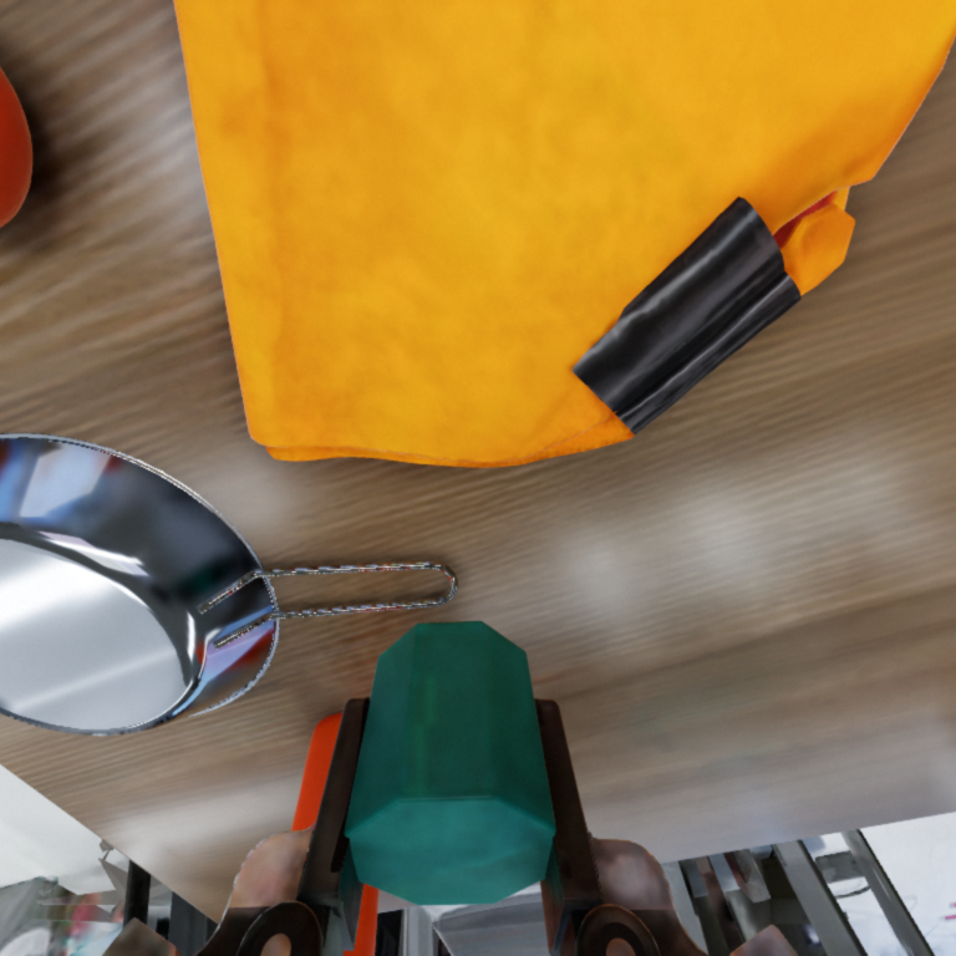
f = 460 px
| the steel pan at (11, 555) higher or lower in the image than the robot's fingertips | Higher. |
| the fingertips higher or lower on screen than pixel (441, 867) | Higher. |
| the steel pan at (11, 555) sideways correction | Left: 13 cm. |
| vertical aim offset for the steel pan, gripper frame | Up: 2 cm. |
